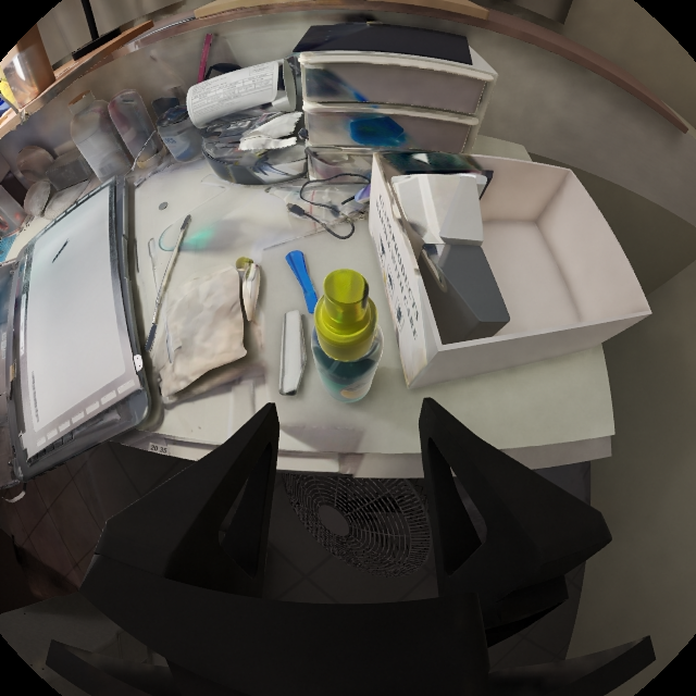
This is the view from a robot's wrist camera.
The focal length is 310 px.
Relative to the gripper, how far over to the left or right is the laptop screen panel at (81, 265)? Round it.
My estimate is 0.33 m to the left.

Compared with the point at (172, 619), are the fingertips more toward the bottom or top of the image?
The fingertips are closer to the top edge than the point at (172, 619).

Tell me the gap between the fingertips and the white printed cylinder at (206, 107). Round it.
It's 0.38 m.

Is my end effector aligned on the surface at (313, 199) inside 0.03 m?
No

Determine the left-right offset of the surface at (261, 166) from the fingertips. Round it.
0.10 m to the left, approximately.

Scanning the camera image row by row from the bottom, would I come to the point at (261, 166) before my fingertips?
No.

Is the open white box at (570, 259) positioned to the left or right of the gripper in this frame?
From what I can see, right.

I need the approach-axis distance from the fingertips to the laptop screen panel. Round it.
That'd be 0.20 m.

